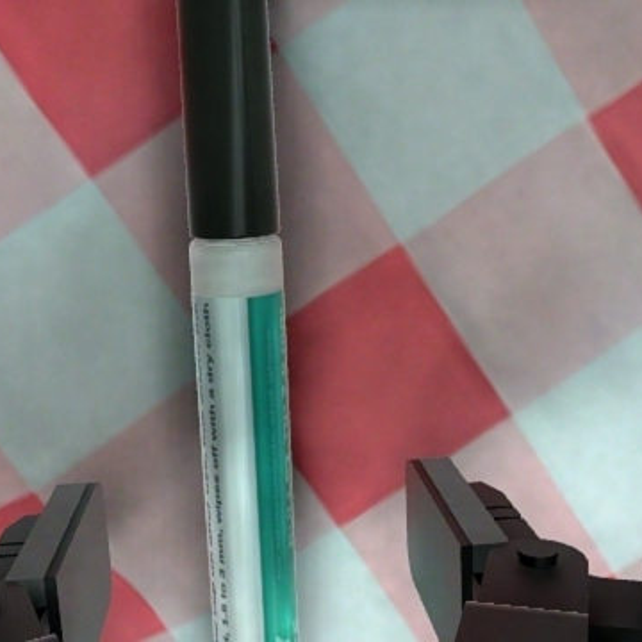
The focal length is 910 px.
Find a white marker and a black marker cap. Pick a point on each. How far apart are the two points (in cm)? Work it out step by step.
White marker: at (245, 316), depth ~ 15.4 cm
Black marker cap: at (245, 118), depth ~ 14.8 cm
Offset across the image ~ 3.2 cm
Depth offset = 15.4 - 14.8 = 0.6 cm
Total distance = sqrt(offset across the image**2 + depth offset**2) = sqrt(3.2**2 + 0.6**2) = 3.3 cm
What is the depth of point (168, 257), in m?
0.17
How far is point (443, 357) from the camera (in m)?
0.18
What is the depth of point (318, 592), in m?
0.18
